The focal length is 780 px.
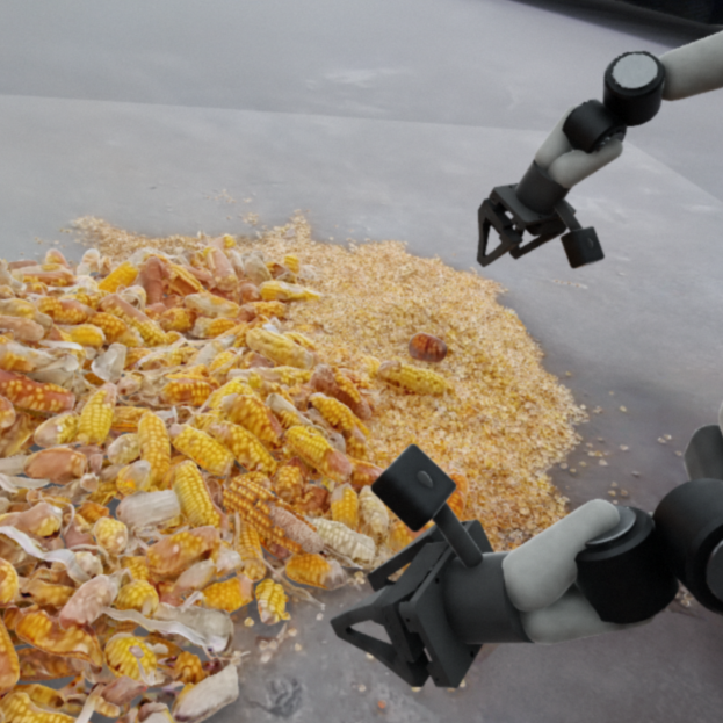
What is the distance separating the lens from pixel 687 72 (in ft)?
2.836

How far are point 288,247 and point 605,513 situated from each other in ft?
3.321

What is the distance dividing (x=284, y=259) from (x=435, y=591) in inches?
32.19

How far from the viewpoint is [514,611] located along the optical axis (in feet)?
1.585

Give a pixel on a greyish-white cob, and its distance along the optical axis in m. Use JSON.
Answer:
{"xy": [201, 698], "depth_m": 0.616}

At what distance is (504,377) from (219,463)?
1.447 ft

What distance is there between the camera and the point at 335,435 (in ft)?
2.883

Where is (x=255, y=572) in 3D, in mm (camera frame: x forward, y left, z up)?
(743, 101, -202)

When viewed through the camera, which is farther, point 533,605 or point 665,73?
point 665,73

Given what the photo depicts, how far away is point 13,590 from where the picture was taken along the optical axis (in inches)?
24.03

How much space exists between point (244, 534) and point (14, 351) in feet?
1.058

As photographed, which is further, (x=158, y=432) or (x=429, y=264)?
(x=429, y=264)

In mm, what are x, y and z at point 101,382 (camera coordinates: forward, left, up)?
(950, 320, -26)

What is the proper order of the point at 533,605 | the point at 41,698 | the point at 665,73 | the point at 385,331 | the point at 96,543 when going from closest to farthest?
the point at 533,605, the point at 41,698, the point at 96,543, the point at 665,73, the point at 385,331

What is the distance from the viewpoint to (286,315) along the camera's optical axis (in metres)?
1.141

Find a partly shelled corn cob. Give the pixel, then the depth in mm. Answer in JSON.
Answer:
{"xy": [257, 499], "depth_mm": 758}

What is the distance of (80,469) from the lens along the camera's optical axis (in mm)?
800

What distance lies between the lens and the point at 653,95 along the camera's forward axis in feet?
2.850

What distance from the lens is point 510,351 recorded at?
1149mm

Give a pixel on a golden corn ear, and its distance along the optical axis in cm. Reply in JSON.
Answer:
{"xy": [337, 412], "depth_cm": 89.5}
